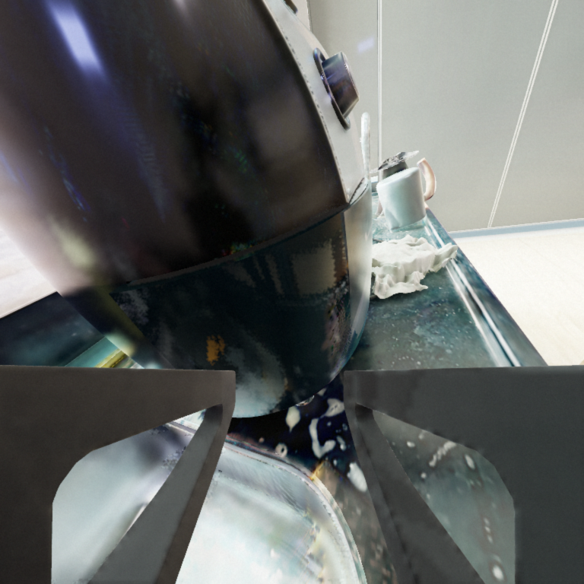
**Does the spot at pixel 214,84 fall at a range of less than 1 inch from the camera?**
No.

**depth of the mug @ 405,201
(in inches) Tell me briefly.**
16.9 inches from the camera.

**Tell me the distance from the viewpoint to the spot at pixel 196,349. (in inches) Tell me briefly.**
Maybe 4.0 inches.

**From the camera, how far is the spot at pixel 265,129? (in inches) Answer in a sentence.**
It's roughly 3.0 inches from the lens.

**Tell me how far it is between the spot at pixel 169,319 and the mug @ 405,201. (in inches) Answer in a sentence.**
The distance is about 19.6 inches.

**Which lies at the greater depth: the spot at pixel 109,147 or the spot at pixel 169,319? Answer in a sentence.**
The spot at pixel 169,319 is the more distant one.

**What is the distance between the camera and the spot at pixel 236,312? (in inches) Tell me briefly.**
Depth: 3.6 inches.

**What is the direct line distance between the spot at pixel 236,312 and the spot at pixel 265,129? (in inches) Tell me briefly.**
Just about 3.0 inches.

